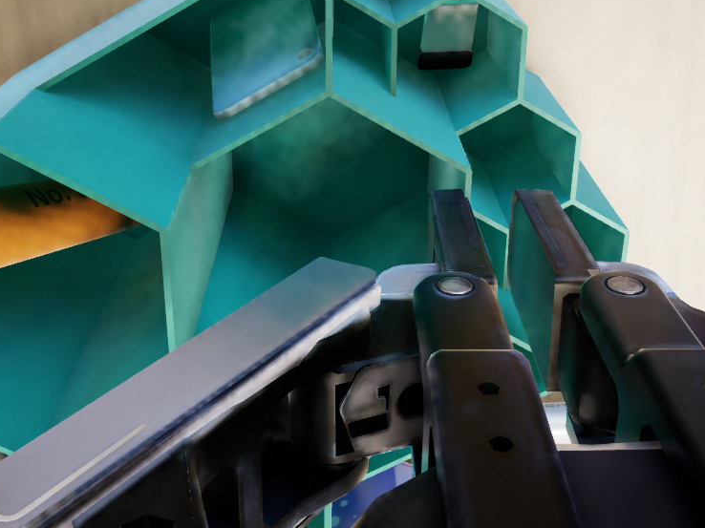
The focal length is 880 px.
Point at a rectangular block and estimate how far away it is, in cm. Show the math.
Position in the image: (244, 33)
Edge pixels: (211, 71), (313, 13)
Size in the image = √((313 − 211)² + (71 − 13)²) = 117 px
Actual size ≈ 2.5 cm
Depth = focal length × actual size ÷ size in the image = 880 × 2.5 ÷ 117 = 18.8 cm
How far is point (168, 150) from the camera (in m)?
0.16
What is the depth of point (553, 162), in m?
0.20
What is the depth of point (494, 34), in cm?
20.2
